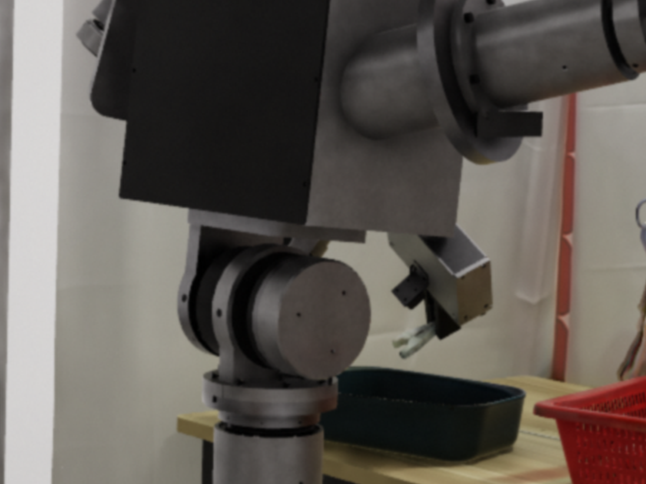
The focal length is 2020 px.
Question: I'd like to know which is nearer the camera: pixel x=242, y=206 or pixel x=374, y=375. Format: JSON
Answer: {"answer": "pixel x=242, y=206"}

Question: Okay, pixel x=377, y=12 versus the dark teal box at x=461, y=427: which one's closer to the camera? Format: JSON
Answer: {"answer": "pixel x=377, y=12"}

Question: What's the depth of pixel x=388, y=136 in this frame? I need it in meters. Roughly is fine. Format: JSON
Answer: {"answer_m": 1.7}

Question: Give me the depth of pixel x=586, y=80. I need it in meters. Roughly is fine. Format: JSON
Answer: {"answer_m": 1.6}

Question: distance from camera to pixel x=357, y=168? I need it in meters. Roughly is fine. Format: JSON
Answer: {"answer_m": 1.7}

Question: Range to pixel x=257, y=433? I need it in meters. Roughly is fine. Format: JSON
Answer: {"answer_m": 1.8}

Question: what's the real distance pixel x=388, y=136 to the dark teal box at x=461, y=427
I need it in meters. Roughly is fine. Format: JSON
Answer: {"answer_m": 0.5}

